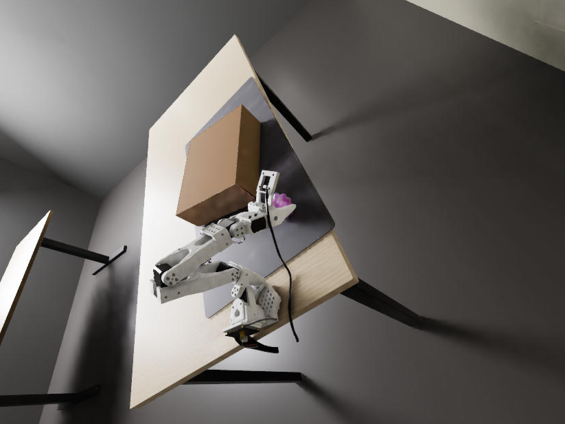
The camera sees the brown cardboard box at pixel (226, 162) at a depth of 0.77m.
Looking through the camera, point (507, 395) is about 0.83m away.
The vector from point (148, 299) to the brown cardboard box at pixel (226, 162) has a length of 0.51m.
